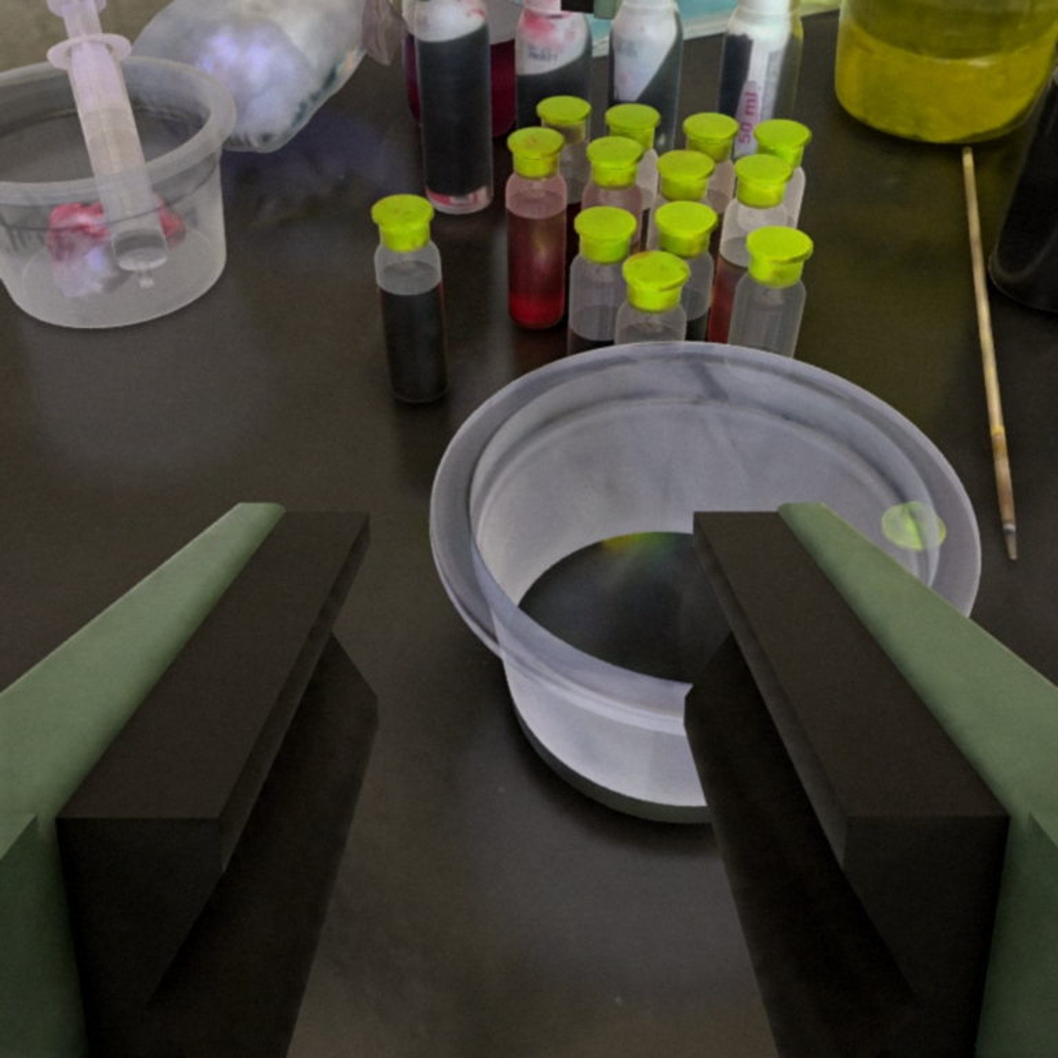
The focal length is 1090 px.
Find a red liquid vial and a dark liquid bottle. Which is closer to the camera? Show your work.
Red liquid vial: pixel (544, 211), depth ≈ 31.9 cm
Dark liquid bottle: pixel (463, 64), depth ≈ 36.0 cm
Depths: 31.9 < 36.0
Answer: red liquid vial
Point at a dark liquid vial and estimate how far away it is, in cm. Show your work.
Location: (422, 327)
Opposite edges: (381, 315), (443, 310)
Size in pixels = √((443 − 381)² + (315 − 310)²) = 62 px
Actual size ≈ 1.7 cm
Depth = focal length × actual size / size in pixels = 1090 × 1.7 / 62 = 29.9 cm
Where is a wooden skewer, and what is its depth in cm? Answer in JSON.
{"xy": [996, 411], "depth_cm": 31.4}
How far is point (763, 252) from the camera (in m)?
0.270
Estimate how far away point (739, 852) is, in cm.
7.8
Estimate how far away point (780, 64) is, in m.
0.343
